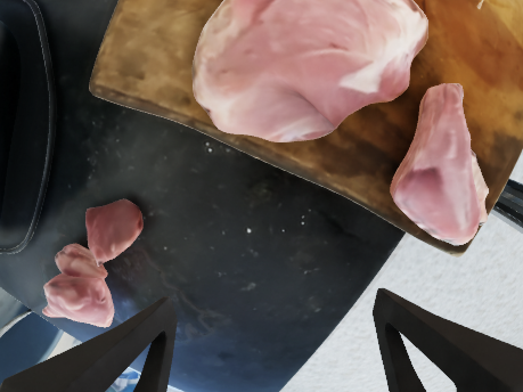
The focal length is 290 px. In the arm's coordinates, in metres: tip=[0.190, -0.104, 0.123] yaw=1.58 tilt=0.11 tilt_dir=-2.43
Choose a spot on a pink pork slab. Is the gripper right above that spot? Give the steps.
Pink pork slab: at (315, 49)
Where the gripper would land: (280, 217)
Error right in the picture ≈ 0.021 m
Error up in the picture ≈ 0.105 m
Picture right, in the arm's axes = (cos(yaw), sin(yaw)) = (cos(1.58), sin(1.58)) = (-0.009, 1.000)
Picture up, in the arm's axes = (-sin(yaw), cos(yaw)) = (-1.000, -0.009)
Move = error right × picture right + error up × picture up = 0.021 × (-0.009, 1.000) + 0.105 × (-1.000, -0.009) = (-0.105, 0.020) m
New position = tip + move = (0.190, -0.104) + (-0.105, 0.020) = (0.085, -0.084) m
Length of the move = √((-0.105)² + 0.020²) = 0.107 m
Lined up (within 0.02 m)? 0.107 ≥ 0.02, so no
